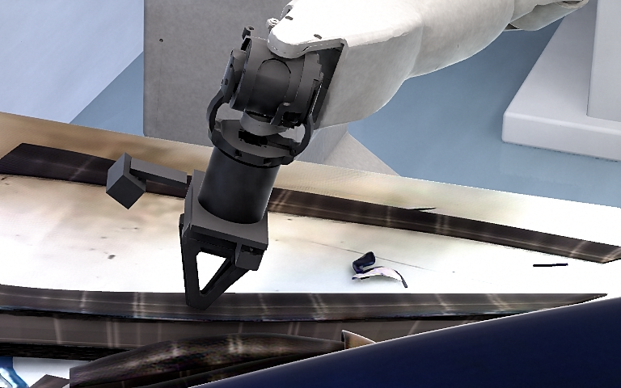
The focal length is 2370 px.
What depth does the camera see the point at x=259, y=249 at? 1.94m.
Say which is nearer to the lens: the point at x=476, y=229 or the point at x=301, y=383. The point at x=301, y=383.
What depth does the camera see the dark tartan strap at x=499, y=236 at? 2.21m.
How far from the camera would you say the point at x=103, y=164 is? 2.31m.
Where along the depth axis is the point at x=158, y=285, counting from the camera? 2.10m.
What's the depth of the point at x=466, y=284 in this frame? 2.13m.
